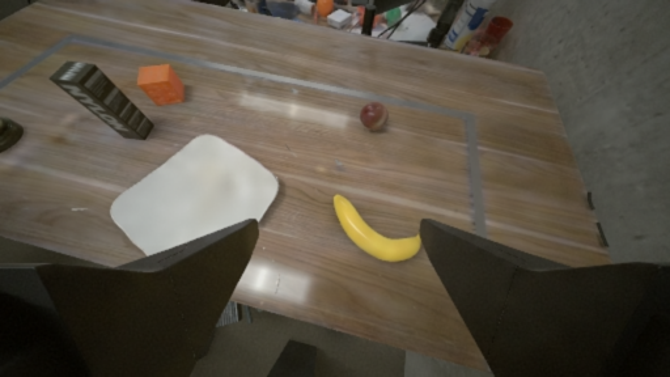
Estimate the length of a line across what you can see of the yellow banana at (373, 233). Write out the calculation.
Real size ≈ 13.2 cm
Edges: (337, 216), (414, 254)
Apparent size = √((414 − 337)² + (254 − 216)²) = 86 px
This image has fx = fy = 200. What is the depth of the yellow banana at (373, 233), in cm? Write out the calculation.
Depth = focal length × real size / apparent size = 200 × 13.2 / 86 = 30.7 cm
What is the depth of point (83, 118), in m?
0.415
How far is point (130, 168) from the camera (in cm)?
37.2
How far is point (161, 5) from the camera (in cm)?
61.1
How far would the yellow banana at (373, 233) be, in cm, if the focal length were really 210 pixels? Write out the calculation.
Depth = focal length × real size / apparent size = 210 × 13.2 / 86 = 32.2 cm
